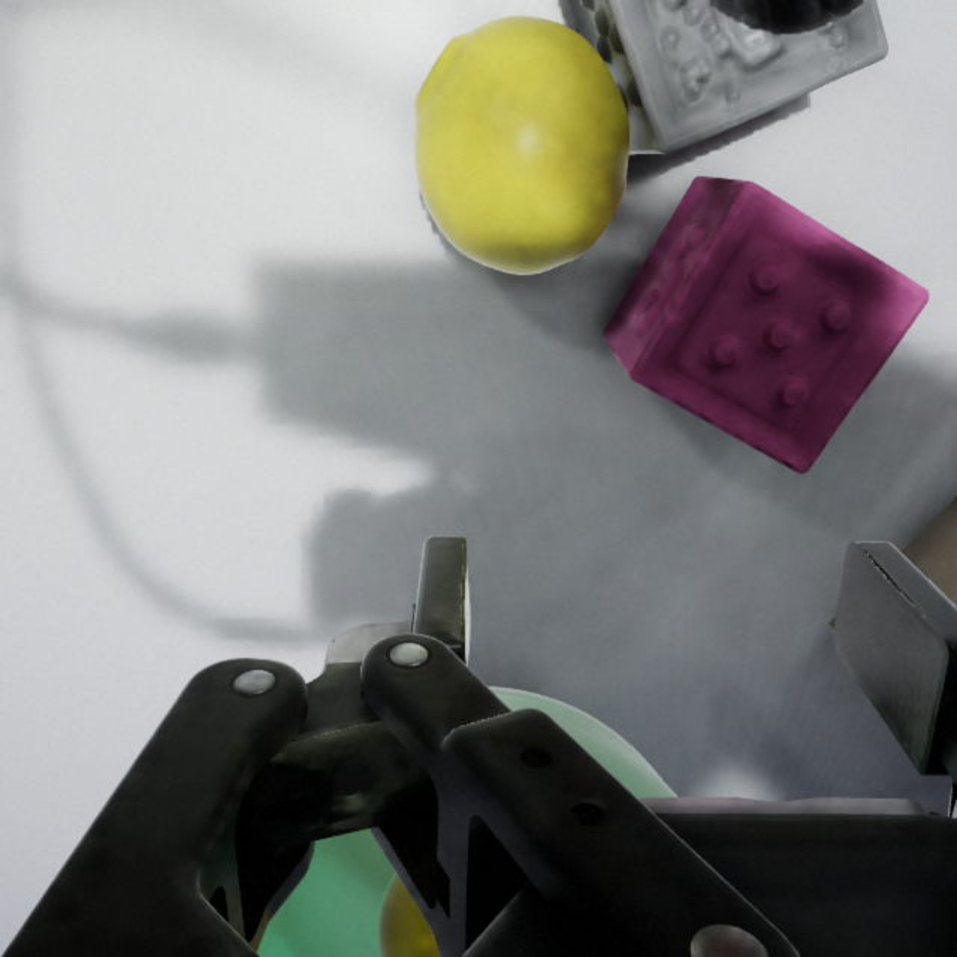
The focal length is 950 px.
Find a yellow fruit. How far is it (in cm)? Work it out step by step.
Location: (530, 157)
Edges: (521, 14), (521, 274)
Apparent size = 274 − 14 = 260 px
True size ≈ 5.9 cm
Distance from the camera = focal length × true size ÷ apparent size = 950 × 5.9 ÷ 260 = 21.6 cm
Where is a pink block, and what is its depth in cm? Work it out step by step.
Location: (827, 316)
Edges: (703, 419), (820, 223)
Apparent size = √((820 − 703)² + (419 − 223)²) = 228 px
True size ≈ 5.3 cm
Distance from the camera = focal length × true size ÷ apparent size = 950 × 5.3 ÷ 228 = 22.1 cm
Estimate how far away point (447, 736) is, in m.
0.098
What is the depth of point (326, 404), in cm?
28.8
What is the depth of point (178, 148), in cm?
26.4
